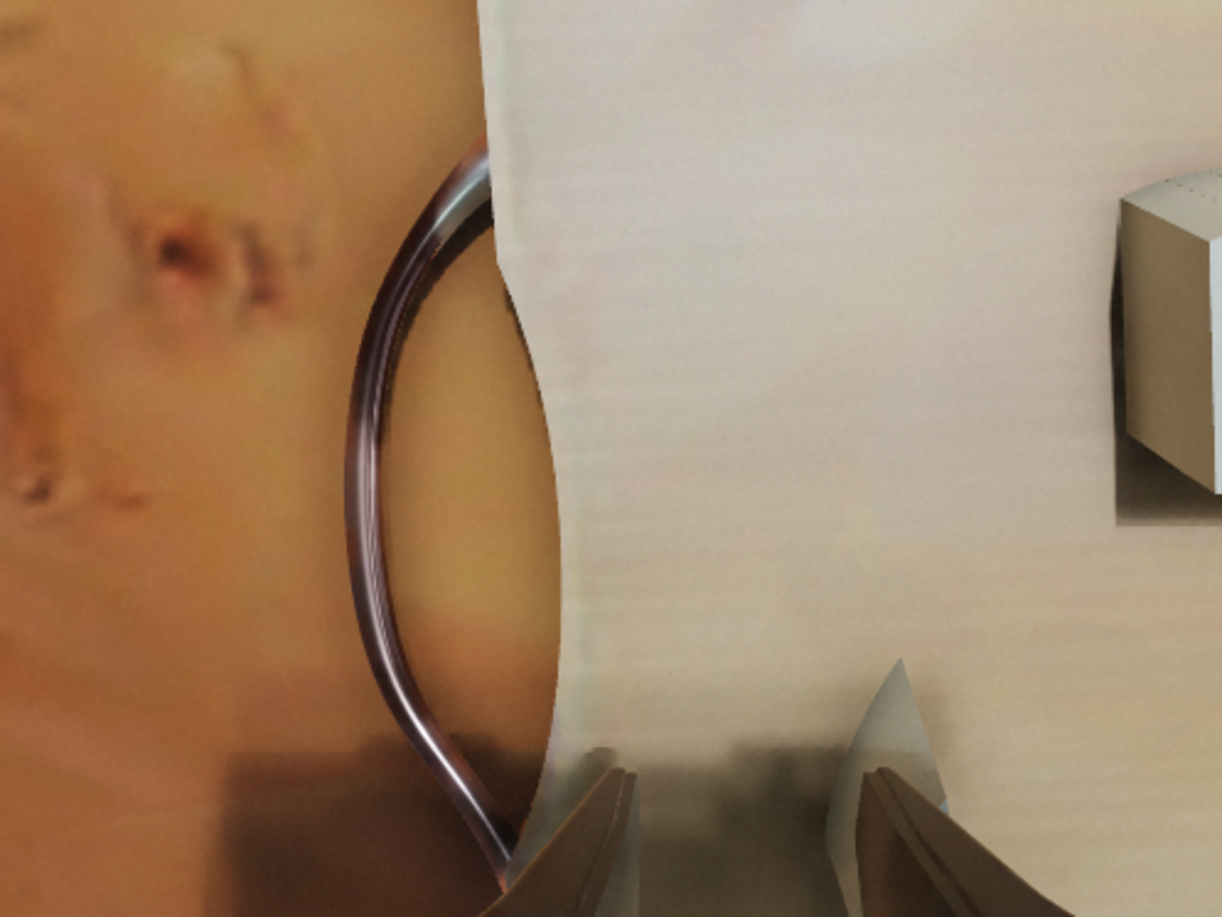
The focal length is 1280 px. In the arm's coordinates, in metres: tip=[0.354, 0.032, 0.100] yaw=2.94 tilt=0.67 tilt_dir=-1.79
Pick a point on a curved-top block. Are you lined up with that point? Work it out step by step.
Curved-top block: pixel (1171, 330)
Going straight down, the gripper lands at: (729, 673)
Gap right in the image ≈ 0.054 m
Gap up in the image ≈ 0.047 m
Image right, in the arm's axes = (cos(yaw), sin(yaw)) = (cos(2.94), sin(2.94)) = (-0.980, 0.200)
Image up, in the arm's axes = (-sin(yaw), cos(yaw)) = (-0.200, -0.980)
Move = gap right × image right + gap up × image up = 0.054 × (-0.980, 0.200) + 0.047 × (-0.200, -0.980) = (-0.062, -0.035) m
New position = tip + move = (0.354, 0.032) + (-0.062, -0.035) = (0.292, -0.003) m
Length of the move = √((-0.062)² + (-0.035)²) = 0.071 m
Lined up (within 0.02 m)? 0.071 ≥ 0.02, so no
